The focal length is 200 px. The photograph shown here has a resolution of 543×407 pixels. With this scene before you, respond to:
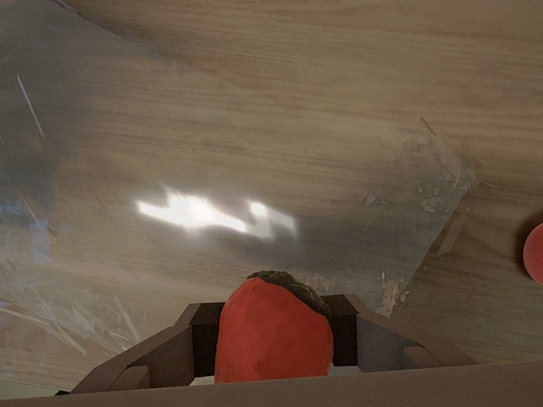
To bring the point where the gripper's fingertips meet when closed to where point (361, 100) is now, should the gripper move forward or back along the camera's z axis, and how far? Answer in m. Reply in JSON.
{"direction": "forward", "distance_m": 0.079}

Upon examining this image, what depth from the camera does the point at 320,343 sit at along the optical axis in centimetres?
6.0

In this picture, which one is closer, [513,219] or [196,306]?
[196,306]

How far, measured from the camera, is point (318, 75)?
0.165 metres

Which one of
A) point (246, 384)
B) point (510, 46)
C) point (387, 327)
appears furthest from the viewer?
point (510, 46)

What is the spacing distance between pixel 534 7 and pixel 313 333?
0.967 ft

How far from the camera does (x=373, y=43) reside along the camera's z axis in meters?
0.163

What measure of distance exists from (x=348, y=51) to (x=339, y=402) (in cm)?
21.0

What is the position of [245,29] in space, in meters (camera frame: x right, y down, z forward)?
(-0.021, -0.143, 0.165)

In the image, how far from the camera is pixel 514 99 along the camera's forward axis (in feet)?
0.532

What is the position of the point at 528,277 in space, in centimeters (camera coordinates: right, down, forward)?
(21.5, 6.2, 16.7)

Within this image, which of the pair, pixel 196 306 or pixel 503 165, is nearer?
pixel 196 306

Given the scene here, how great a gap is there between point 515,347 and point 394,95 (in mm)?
236

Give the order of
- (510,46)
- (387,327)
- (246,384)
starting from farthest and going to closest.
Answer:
(510,46) > (387,327) > (246,384)

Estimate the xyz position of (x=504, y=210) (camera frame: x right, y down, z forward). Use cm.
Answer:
(19.2, 0.6, 16.6)

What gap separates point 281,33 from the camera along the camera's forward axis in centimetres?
16.4

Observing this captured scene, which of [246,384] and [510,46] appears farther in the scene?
[510,46]

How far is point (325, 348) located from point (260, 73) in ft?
0.611

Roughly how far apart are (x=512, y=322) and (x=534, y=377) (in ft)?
0.728

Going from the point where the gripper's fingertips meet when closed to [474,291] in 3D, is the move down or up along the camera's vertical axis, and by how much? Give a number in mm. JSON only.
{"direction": "down", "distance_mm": 27}

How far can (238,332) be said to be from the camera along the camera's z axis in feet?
0.198

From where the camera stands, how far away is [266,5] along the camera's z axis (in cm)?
16.4

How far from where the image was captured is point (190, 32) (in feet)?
0.543

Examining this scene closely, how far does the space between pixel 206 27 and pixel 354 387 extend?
0.230 meters

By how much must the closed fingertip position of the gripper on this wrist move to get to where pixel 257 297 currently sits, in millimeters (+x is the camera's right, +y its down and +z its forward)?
(-6, -17, -20)

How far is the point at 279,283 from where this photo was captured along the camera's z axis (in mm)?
69

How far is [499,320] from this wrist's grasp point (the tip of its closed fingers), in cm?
21.5
